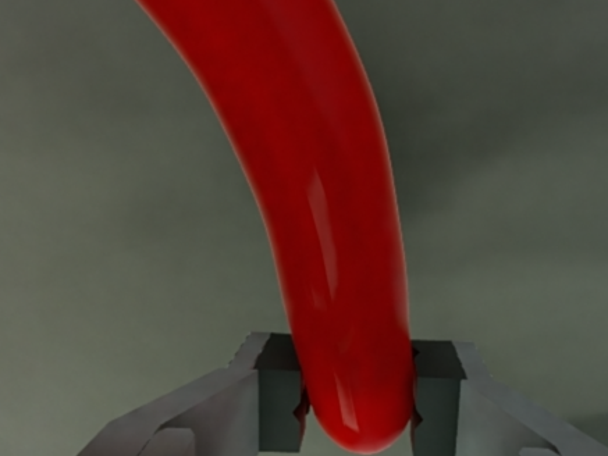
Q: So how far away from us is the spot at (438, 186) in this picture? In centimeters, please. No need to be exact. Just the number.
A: 11
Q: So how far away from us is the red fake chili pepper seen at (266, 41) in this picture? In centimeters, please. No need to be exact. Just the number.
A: 4
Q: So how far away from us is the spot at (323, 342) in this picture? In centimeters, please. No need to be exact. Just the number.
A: 6
